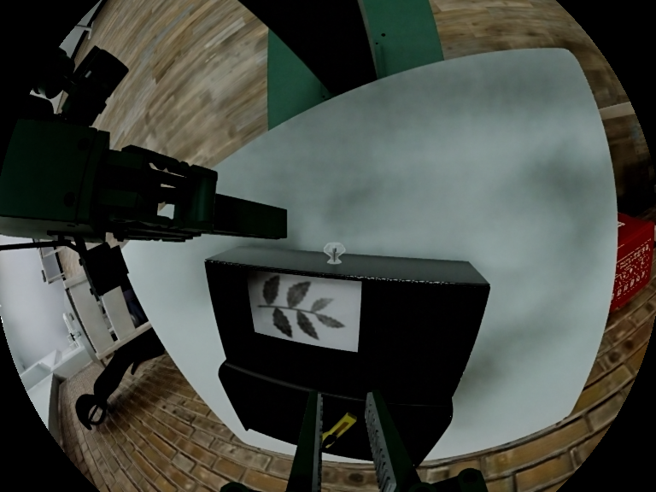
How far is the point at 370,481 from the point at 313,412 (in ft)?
1.47

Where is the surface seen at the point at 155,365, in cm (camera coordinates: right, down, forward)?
(-121.8, 84.3, 116.1)

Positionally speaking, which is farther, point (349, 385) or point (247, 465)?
point (247, 465)

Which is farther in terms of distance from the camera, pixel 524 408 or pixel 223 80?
pixel 223 80

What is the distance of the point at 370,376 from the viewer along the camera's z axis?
0.21 metres

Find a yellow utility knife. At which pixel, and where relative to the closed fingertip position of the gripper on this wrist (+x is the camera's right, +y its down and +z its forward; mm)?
[328,439], offset (-10, 122, 82)

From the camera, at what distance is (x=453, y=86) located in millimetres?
145

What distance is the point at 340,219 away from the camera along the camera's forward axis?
20.9 cm

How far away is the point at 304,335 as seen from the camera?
235 mm

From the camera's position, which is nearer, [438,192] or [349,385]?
[438,192]

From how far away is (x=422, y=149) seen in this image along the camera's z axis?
172mm

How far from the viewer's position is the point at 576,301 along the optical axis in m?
0.15

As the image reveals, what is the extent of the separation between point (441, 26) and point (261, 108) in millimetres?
938

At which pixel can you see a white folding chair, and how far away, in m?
[99,334], 0.557 m

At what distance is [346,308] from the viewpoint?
0.21 m

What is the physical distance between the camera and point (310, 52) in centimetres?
32.4

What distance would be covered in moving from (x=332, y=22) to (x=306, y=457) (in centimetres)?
45.6

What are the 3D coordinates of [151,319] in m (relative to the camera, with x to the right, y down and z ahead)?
(-0.384, 0.161, 0.383)

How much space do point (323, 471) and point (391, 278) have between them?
52.7 centimetres
